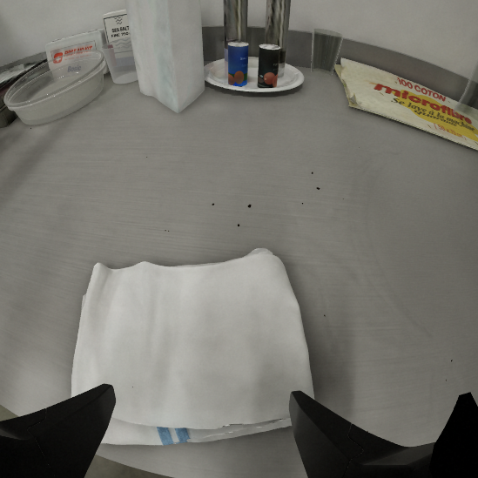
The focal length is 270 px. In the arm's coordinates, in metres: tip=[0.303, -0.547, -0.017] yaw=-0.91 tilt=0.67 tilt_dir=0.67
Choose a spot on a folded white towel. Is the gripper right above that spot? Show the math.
Folded white towel: at (172, 360)
Where the gripper would land: (211, 402)
Offset right in the image ≈ -0.031 m
Offset up in the image ≈ 0.033 m
Image right, in the arm's axes = (cos(yaw), sin(yaw)) = (cos(-0.91), sin(-0.91)) = (0.614, -0.790)
Image up, in the arm's axes = (-sin(yaw), cos(yaw)) = (0.790, 0.614)
Move = offset right · image right + offset up · image up = -0.031 · (0.614, -0.790) + 0.033 · (0.790, 0.614) = (0.007, 0.045) m
New position = tip + move = (0.303, -0.547) + (0.007, 0.045) = (0.310, -0.502) m
Distance to move = √(0.007² + 0.045²) = 0.046 m
Lined up (within 0.02 m)? 0.046 ≥ 0.02, so no
